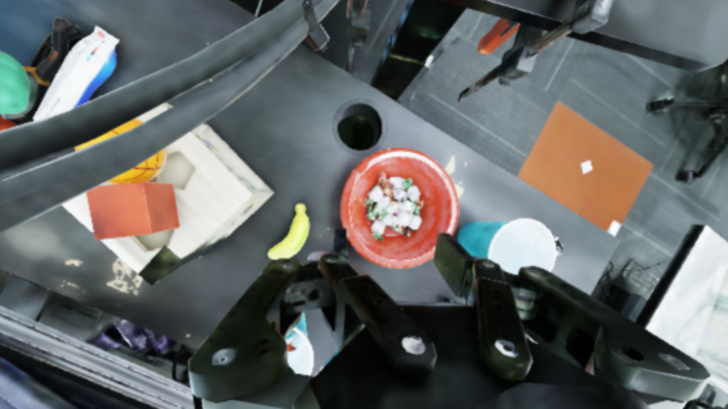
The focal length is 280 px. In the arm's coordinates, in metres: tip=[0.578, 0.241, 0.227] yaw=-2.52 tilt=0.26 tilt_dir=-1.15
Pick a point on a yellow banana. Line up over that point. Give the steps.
Yellow banana: pixel (276, 252)
Going straight down, the gripper lands at: (351, 212)
Gap right in the picture ≈ -0.107 m
Gap up in the picture ≈ -0.066 m
Picture right, in the arm's axes = (cos(yaw), sin(yaw)) = (cos(-2.52), sin(-2.52)) = (-0.813, -0.582)
Picture up, in the arm's axes = (-sin(yaw), cos(yaw)) = (0.582, -0.813)
Move = gap right × picture right + gap up × picture up = -0.107 × (-0.813, -0.582) + (-0.066) × (0.582, -0.813) = (0.049, 0.116) m
Target = tip + move = (0.578, 0.241) + (0.049, 0.116) = (0.627, 0.357) m
Length of the move = √(0.049² + 0.116²) = 0.126 m
Lined up before moving (within 0.02 m)? 0.126 ≥ 0.02, so no
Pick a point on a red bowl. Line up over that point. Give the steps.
Red bowl: pixel (428, 172)
Going straight down, the gripper lands at: (351, 212)
Gap right in the picture ≈ 0.118 m
Gap up in the picture ≈ 0.063 m
Picture right, in the arm's axes = (cos(yaw), sin(yaw)) = (cos(-2.52), sin(-2.52)) = (-0.813, -0.582)
Picture up, in the arm's axes = (-sin(yaw), cos(yaw)) = (0.582, -0.813)
Move = gap right × picture right + gap up × picture up = 0.118 × (-0.813, -0.582) + 0.063 × (0.582, -0.813) = (-0.059, -0.120) m
Target = tip + move = (0.578, 0.241) + (-0.059, -0.120) = (0.519, 0.121) m
Length of the move = √((-0.059)² + (-0.120)²) = 0.134 m
Lined up before moving (within 0.02 m)? 0.134 ≥ 0.02, so no
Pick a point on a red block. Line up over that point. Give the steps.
Red block: pixel (126, 220)
Going straight down, the gripper lands at: (351, 212)
Gap right in the picture ≈ -0.210 m
Gap up in the picture ≈ -0.002 m
Picture right, in the arm's axes = (cos(yaw), sin(yaw)) = (cos(-2.52), sin(-2.52)) = (-0.813, -0.582)
Picture up, in the arm's axes = (-sin(yaw), cos(yaw)) = (0.582, -0.813)
Move = gap right × picture right + gap up × picture up = -0.210 × (-0.813, -0.582) + (-0.002) × (0.582, -0.813) = (0.170, 0.124) m
Target = tip + move = (0.578, 0.241) + (0.170, 0.124) = (0.748, 0.365) m
Length of the move = √(0.170² + 0.124²) = 0.210 m
Lined up before moving (within 0.02 m)? 0.210 ≥ 0.02, so no
